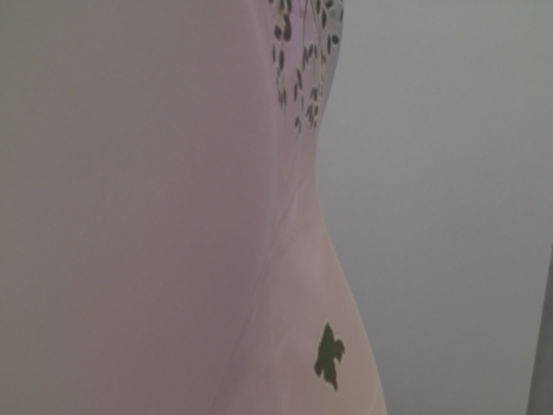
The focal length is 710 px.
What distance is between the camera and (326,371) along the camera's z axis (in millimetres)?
485

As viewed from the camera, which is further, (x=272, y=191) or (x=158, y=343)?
(x=272, y=191)

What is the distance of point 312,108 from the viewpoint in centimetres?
46.5

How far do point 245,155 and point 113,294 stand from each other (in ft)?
0.26

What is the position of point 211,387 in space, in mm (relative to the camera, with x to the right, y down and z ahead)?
(-28, 77, 303)

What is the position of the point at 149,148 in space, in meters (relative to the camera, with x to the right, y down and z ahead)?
(-0.037, -0.017, 0.207)

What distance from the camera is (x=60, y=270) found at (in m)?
0.19

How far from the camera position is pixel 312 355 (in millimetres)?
466

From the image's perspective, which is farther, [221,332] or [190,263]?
[221,332]

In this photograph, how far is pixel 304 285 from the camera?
0.46 meters

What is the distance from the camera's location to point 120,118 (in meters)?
0.19

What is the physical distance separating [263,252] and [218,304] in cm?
6.2

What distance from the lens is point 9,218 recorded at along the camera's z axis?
0.556 ft

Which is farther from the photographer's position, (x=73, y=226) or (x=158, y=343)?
(x=158, y=343)

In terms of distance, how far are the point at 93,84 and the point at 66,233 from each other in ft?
0.13

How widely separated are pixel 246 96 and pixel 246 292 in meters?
0.09

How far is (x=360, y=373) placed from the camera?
21.43 inches
